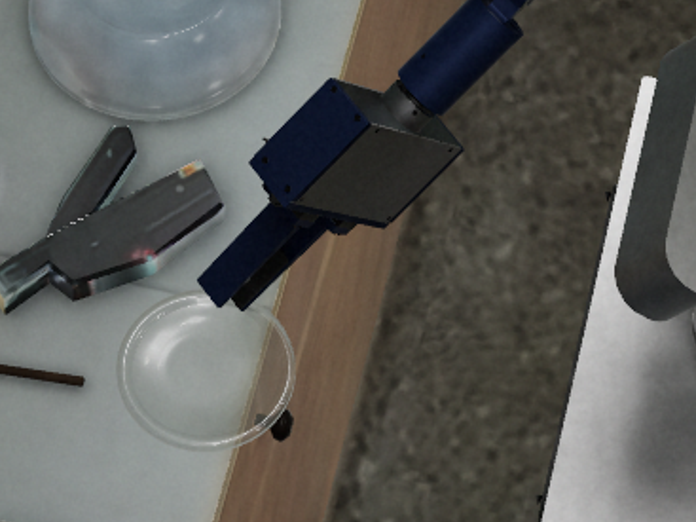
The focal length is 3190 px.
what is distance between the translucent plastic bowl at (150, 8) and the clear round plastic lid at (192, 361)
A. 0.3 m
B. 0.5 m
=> A
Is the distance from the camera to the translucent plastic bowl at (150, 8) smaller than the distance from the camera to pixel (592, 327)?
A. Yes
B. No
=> B
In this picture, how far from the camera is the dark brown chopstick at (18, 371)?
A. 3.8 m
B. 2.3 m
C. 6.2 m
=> B
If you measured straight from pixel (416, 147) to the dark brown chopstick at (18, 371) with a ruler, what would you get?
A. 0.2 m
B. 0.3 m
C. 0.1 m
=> B
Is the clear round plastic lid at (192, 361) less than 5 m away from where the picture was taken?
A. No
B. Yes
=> B
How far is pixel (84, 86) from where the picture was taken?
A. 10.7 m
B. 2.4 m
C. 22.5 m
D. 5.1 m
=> B
